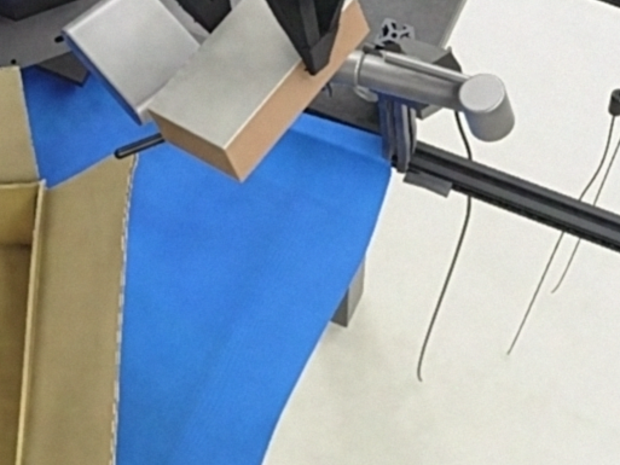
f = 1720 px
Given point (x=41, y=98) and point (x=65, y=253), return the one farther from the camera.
Point (x=41, y=98).
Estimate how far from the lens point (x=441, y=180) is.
4.1 feet.
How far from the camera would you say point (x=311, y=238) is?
4.1 feet.
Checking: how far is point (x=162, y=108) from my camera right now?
2.9 feet.
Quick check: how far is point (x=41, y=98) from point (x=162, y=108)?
1.4 feet.
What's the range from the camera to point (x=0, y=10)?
4.1 feet.
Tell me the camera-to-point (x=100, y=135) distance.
4.2 feet.
